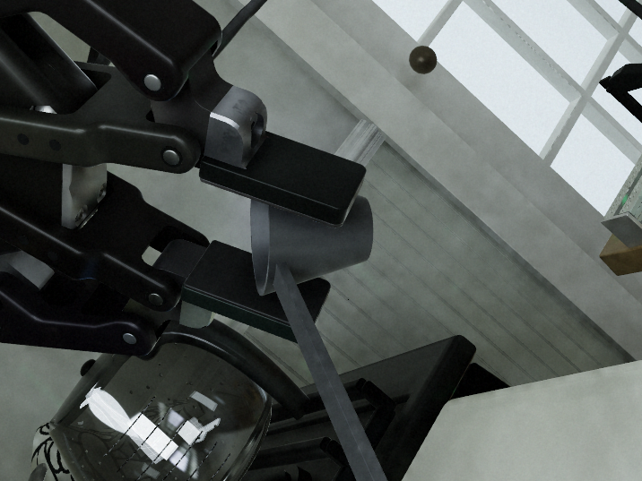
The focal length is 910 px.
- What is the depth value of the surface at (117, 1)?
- approx. 208 mm
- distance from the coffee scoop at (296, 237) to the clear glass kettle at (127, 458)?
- approx. 457 mm
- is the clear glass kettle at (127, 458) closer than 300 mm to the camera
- nope
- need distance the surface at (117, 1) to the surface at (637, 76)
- approx. 797 mm
